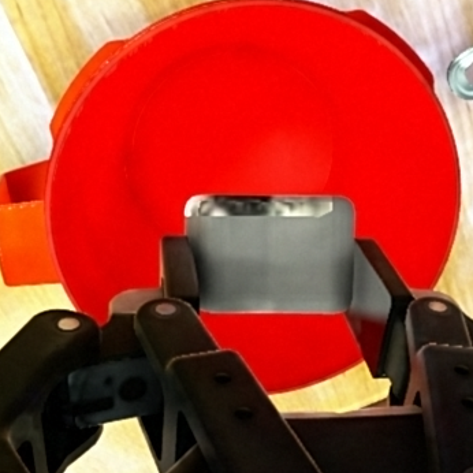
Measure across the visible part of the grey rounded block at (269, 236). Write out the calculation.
True span ≈ 2.9 cm
Endpoints: (269, 195), (269, 313)
Span in the image = 313 - 195 = 118 px
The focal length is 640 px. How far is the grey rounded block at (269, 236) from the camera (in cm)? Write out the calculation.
Distance = focal length * true span / span in the image = 640 * 2.9 / 118 = 15.7 cm
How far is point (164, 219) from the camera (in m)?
0.283
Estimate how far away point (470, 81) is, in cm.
26.1
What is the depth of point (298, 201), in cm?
15.6
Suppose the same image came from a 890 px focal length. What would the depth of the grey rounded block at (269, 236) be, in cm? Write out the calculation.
Distance = focal length * true span / span in the image = 890 * 2.9 / 118 = 21.9 cm
